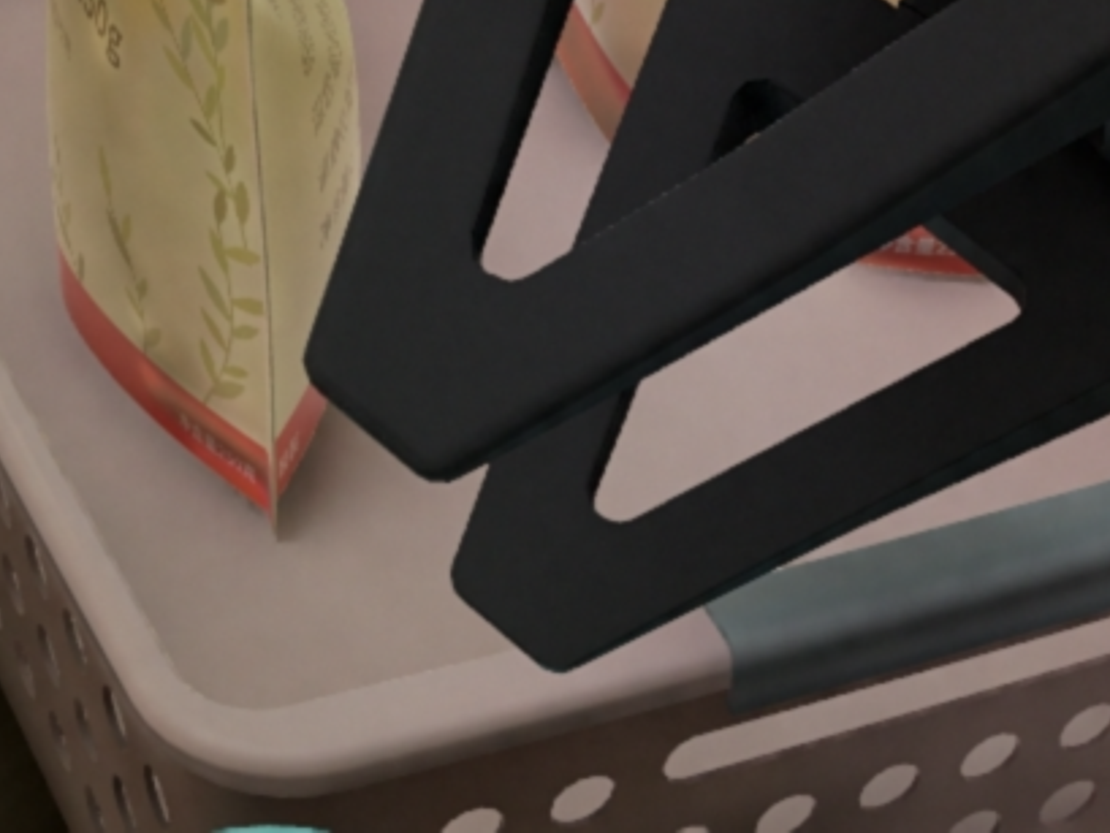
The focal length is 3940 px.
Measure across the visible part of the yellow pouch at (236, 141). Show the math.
Real size ≈ 4.9 cm
Opposite edges: (49, 141), (358, 141)
Size in the image = 358 − 49 = 309 px
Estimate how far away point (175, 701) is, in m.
0.442
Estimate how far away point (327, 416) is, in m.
0.608
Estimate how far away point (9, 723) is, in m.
0.556
